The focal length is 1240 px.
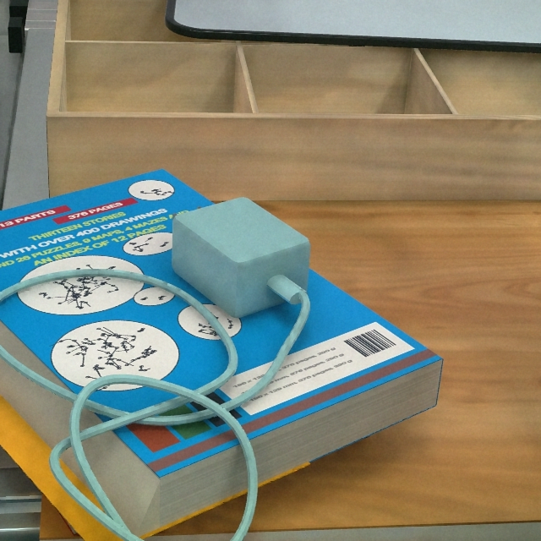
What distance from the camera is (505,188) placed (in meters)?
0.699

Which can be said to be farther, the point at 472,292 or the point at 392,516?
the point at 472,292

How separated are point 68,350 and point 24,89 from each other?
1.428 ft

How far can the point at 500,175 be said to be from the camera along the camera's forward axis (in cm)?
69.5

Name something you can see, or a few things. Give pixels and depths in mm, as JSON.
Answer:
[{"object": "mint green charger", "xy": [255, 248], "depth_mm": 489}, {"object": "mint green charging cable", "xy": [111, 517], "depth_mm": 402}]

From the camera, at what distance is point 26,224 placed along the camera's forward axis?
0.552 m

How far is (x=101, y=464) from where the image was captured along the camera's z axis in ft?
1.412

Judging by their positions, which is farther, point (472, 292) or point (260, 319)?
point (472, 292)

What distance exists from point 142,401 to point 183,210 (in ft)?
0.493

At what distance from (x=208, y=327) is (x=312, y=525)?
0.087m

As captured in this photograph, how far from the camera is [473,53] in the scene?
777 mm

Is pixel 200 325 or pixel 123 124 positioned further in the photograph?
pixel 123 124

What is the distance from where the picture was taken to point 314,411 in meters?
0.443

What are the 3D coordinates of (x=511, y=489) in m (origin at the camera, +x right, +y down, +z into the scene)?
(0.094, 0.085, 0.484)

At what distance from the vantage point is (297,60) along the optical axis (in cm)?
76.6

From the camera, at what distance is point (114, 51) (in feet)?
2.462

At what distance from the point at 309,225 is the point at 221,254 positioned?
18.5cm

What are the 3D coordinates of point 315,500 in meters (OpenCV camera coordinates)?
(0.017, 0.087, 0.471)
